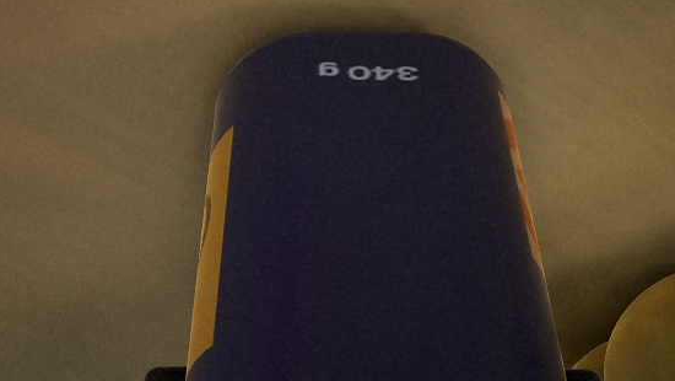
Question: Camera distance of point (293, 272)? Report lengths in inches. Roughly is fine.
Answer: 6 in.

Question: Tell me if point (388, 267) is beyond 12 in from the camera.
Answer: No.

Question: From where this photo was taken, how far away is point (273, 315)? Report lengths in inches. Roughly is fine.
Answer: 5 in.

Question: i need the depth for point (417, 322)
Report lengths in inches. Roughly is fine.
Answer: 5 in.

Question: Is point (482, 296) less than 4 in out from the lens?
Answer: No.

Question: please estimate depth for point (371, 366)
Report lengths in inches. Roughly is fine.
Answer: 5 in.

Question: How far back from the lens is point (431, 338)? Report lengths in inches. Roughly is fine.
Answer: 5 in.

